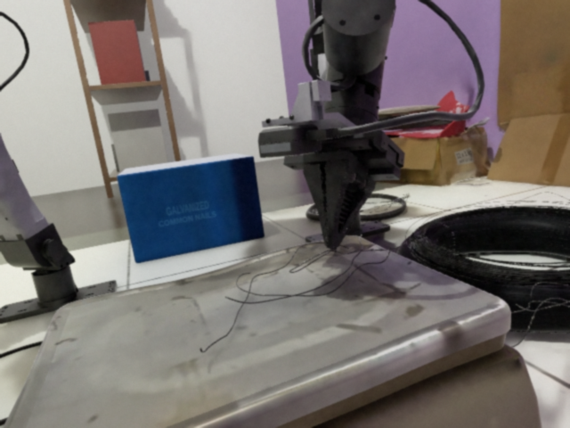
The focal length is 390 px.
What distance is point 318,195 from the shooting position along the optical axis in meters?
0.359

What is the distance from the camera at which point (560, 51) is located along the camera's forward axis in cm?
119.5

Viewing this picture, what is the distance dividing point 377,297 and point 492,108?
143.1cm

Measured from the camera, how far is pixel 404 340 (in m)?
0.255

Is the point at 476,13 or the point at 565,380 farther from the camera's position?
the point at 476,13

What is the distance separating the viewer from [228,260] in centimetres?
86.0

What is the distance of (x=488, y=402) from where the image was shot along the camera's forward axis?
263 millimetres

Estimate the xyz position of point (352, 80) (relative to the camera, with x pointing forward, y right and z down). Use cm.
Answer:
(35.8, 6.2, -12.3)

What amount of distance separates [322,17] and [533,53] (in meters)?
1.297

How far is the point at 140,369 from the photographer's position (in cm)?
26.2

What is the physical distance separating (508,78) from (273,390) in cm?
150.8

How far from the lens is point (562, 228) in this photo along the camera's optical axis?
63.7 centimetres

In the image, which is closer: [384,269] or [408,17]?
[384,269]

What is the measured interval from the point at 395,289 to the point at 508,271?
22.8 centimetres

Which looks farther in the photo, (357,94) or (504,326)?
(357,94)

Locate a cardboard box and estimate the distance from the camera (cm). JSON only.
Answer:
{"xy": [442, 168], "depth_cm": 134.9}

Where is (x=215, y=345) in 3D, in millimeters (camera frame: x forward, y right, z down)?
(279, -50, 94)

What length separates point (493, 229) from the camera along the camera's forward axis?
2.280 feet
